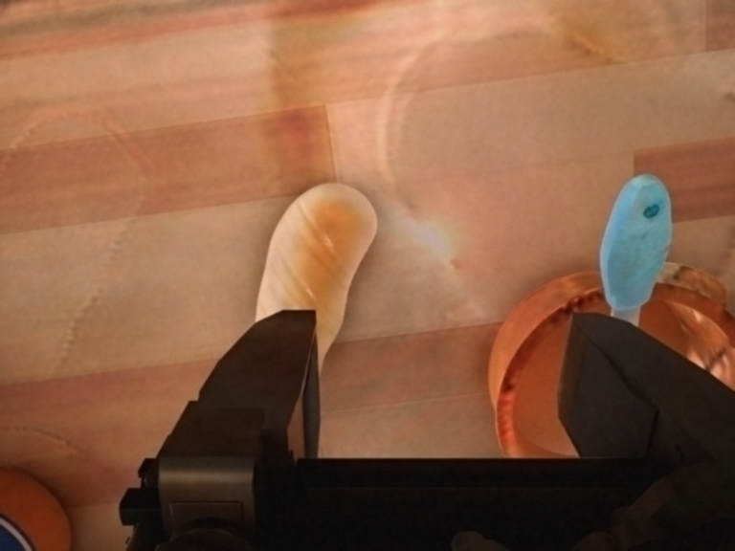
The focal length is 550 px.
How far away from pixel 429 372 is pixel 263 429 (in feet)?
0.497

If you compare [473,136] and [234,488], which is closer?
[234,488]

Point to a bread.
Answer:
(338, 238)

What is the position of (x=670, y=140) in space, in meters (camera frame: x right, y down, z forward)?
(0.110, -0.049, 0.199)

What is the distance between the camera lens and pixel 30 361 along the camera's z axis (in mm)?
218

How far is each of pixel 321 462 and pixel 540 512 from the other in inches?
1.25

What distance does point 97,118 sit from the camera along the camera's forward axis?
195mm

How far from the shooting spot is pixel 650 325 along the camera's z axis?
0.700 feet

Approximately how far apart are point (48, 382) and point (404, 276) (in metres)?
0.150

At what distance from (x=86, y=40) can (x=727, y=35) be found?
0.223 m

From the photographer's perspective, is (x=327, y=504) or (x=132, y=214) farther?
(x=132, y=214)

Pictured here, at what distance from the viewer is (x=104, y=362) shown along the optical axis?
21.8 centimetres

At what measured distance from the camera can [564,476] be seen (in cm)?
8.0

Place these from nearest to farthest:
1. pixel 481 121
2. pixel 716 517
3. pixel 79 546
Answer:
pixel 716 517, pixel 481 121, pixel 79 546

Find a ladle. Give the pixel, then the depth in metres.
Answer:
(647, 209), 0.139 metres

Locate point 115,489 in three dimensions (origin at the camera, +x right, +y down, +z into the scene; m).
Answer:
(-0.107, 0.091, 0.232)

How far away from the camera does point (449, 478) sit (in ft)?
0.267

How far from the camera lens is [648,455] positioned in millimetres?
84

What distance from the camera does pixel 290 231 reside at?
18.4 centimetres
